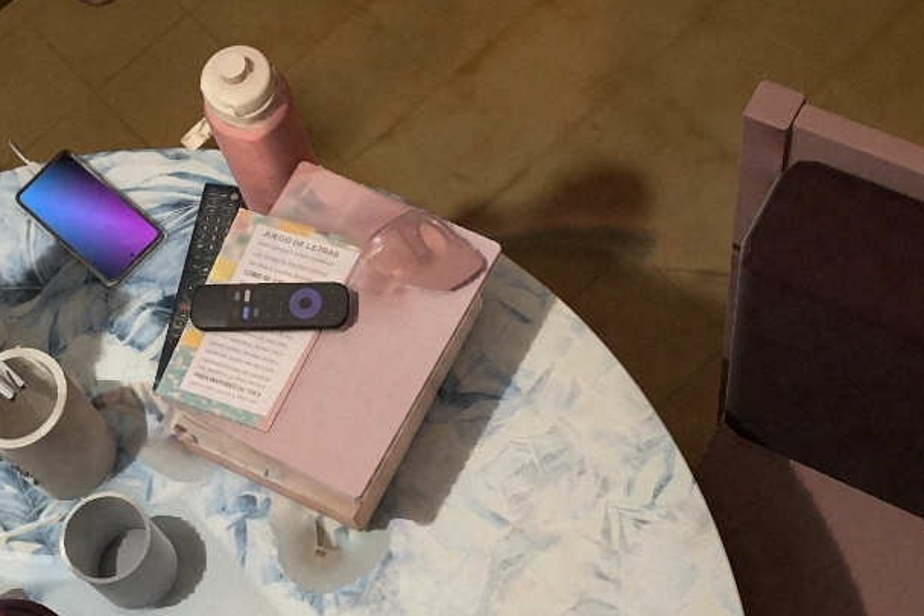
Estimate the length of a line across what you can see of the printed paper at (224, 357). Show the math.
Physical size ~ 11.2 cm
Edges: (179, 342), (294, 381)
Size in the image = sqrt((294 - 179)**2 + (381 - 342)**2) = 121 px
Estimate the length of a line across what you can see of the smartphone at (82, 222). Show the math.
Physical size ~ 7.7 cm
Edges: (63, 245), (114, 188)
Size in the image = sqrt((114 - 63)**2 + (245 - 188)**2) = 76 px
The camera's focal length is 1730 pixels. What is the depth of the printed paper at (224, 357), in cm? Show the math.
Depth = focal length * physical size / size in the image = 1730 * 11.2 / 121 = 160.1 cm
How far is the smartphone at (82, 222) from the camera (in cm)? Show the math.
Depth = focal length * physical size / size in the image = 1730 * 7.7 / 76 = 175.3 cm
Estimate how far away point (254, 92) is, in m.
1.467
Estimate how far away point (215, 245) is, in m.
1.673
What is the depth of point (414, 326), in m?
1.481
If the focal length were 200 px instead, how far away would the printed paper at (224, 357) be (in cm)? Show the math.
Depth = focal length * physical size / size in the image = 200 * 11.2 / 121 = 18.5 cm
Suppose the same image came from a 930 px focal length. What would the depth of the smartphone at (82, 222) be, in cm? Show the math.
Depth = focal length * physical size / size in the image = 930 * 7.7 / 76 = 94.2 cm
